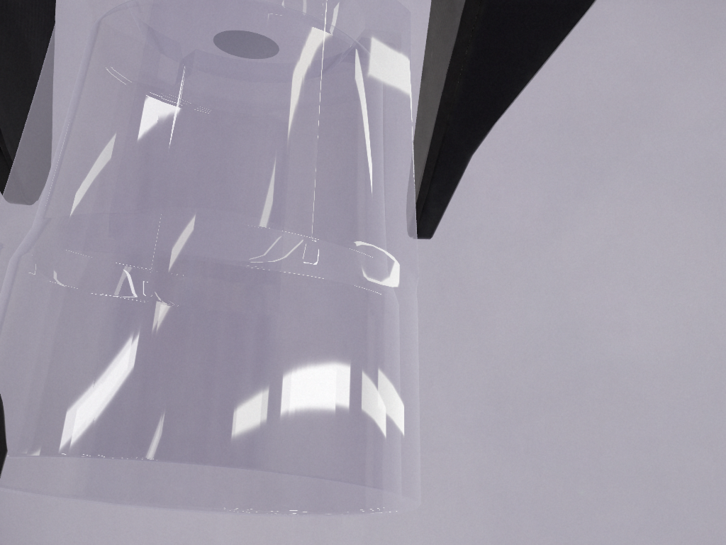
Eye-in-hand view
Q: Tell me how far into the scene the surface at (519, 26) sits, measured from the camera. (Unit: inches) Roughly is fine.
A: The camera is separated from the surface at (519, 26) by 5 in.
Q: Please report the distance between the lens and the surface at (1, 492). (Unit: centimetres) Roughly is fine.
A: From the lens, the surface at (1, 492) is about 51 cm away.
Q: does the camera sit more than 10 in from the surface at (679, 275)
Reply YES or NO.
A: YES.
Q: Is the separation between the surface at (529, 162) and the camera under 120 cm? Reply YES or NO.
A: YES.
